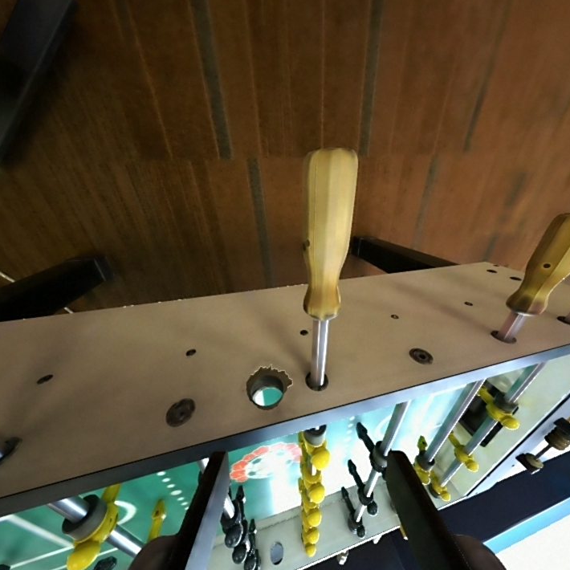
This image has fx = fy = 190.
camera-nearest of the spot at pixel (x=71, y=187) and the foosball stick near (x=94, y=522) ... foosball stick near (x=94, y=522)
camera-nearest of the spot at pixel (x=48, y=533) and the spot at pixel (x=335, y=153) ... spot at pixel (x=335, y=153)
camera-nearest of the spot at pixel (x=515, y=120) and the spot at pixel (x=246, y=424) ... spot at pixel (x=246, y=424)
